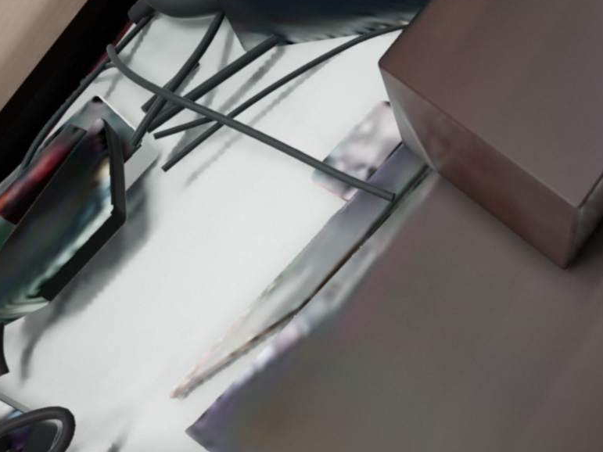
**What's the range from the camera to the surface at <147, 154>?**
338 millimetres

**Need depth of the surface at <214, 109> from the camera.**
346 millimetres

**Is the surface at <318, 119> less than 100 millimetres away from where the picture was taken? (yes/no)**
No

